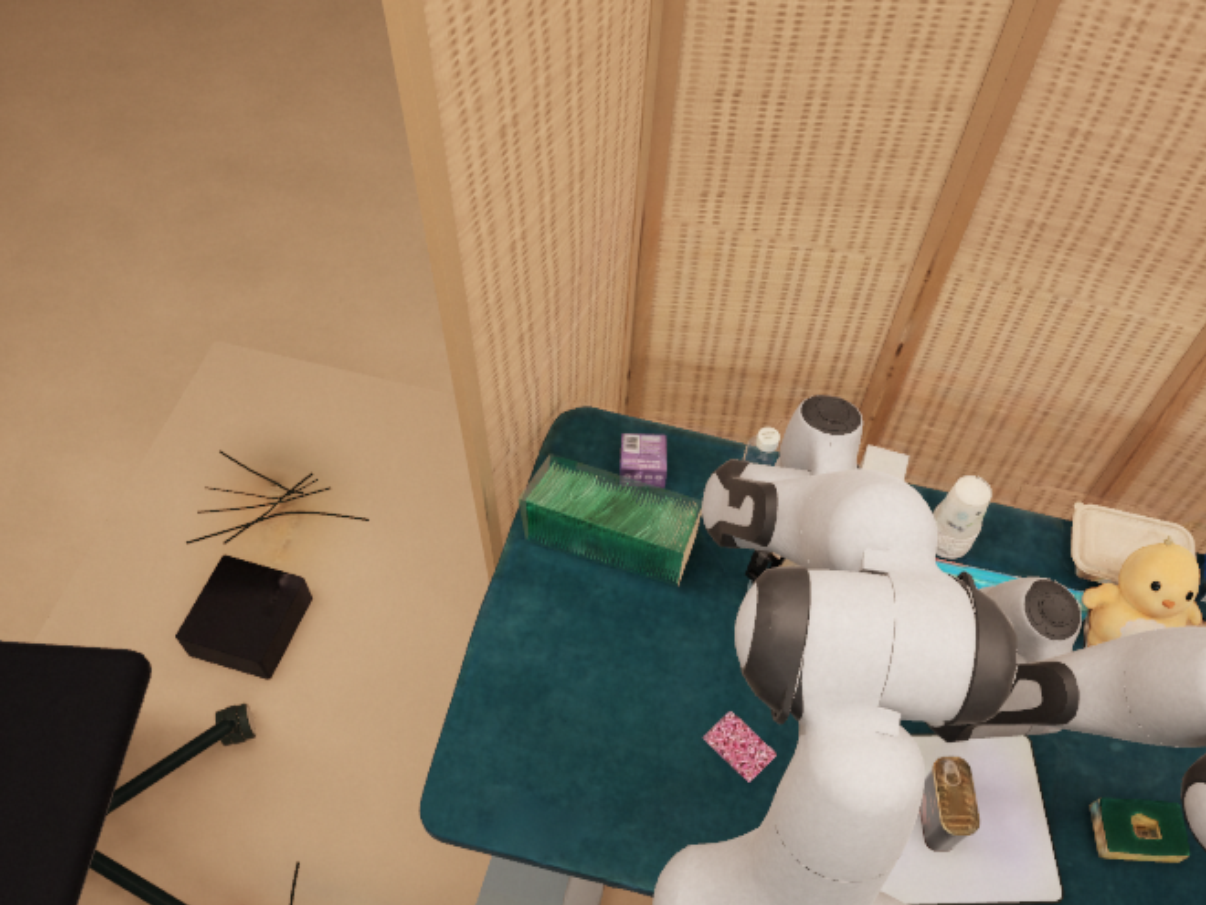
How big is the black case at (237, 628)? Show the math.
Real span ~ 22.2 cm
Endpoints: (219, 665), (270, 567)
Span in the image = sqrt((270 - 219)**2 + (665 - 567)**2) = 110 px
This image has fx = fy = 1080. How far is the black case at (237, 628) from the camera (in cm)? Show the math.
Distance = focal length * real span / span in the image = 1080 * 22.2 / 110 = 218.0 cm
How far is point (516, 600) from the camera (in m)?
1.533
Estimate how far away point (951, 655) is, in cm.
79.8
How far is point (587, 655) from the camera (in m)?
1.500
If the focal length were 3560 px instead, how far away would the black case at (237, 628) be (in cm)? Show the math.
Distance = focal length * real span / span in the image = 3560 * 22.2 / 110 = 718.5 cm
